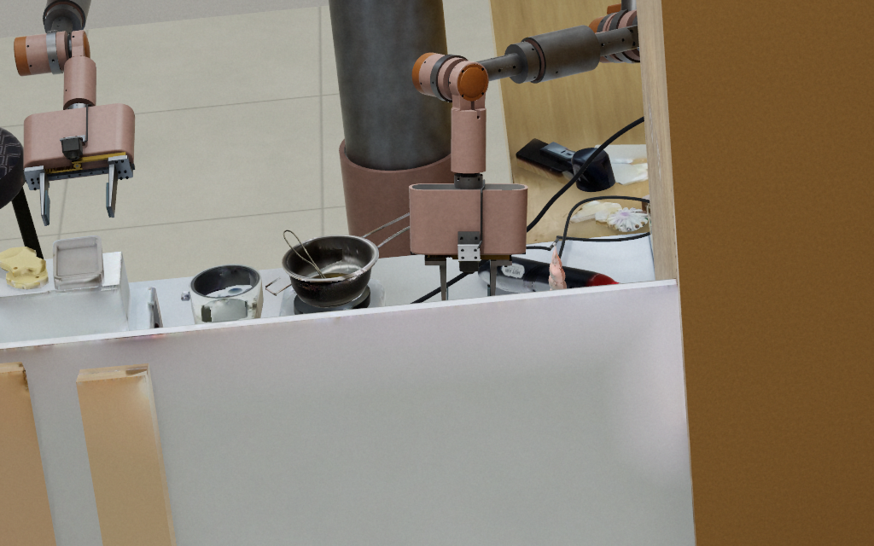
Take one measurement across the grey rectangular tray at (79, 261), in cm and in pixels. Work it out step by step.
Real size ≈ 6.4 cm
Edge pixels: (53, 265), (103, 259)
Size in the image = sqrt((103 - 53)^2 + (265 - 259)^2) = 50 px
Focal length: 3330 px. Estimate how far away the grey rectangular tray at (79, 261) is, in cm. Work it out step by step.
Distance from the camera = focal length * real size / size in the image = 3330 * 6.4 / 50 = 426.2 cm
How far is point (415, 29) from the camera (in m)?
4.546
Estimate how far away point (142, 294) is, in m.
4.362
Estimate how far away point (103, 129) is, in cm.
437.0
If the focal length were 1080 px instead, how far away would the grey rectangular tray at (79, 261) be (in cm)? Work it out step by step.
Distance from the camera = focal length * real size / size in the image = 1080 * 6.4 / 50 = 138.2 cm
